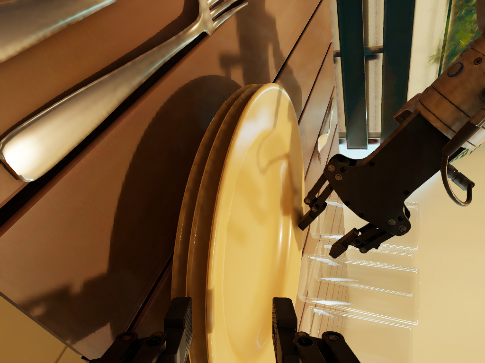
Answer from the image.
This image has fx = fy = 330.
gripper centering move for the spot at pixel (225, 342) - Left by 0 inches, down by 1 inch
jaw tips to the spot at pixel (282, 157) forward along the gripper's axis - 6 inches
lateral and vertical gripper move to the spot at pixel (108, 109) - Left by 2 inches, up by 3 inches
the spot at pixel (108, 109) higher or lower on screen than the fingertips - Higher
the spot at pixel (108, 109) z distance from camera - 5 inches
